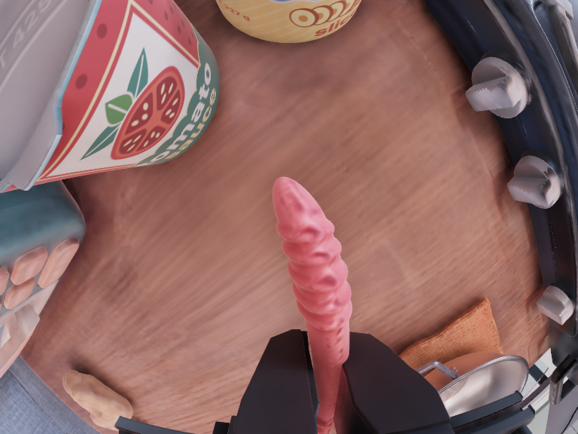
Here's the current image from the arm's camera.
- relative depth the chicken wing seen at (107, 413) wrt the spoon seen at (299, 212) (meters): 0.072
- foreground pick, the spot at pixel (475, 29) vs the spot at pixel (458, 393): spot at pixel (475, 29)
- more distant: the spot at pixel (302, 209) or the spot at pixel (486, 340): spot at pixel (486, 340)
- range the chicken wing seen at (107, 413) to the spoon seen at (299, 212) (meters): 0.201
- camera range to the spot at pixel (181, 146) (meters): 0.096
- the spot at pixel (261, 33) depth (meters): 0.090
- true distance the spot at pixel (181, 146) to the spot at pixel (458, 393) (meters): 0.221
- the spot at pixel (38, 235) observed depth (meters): 0.067
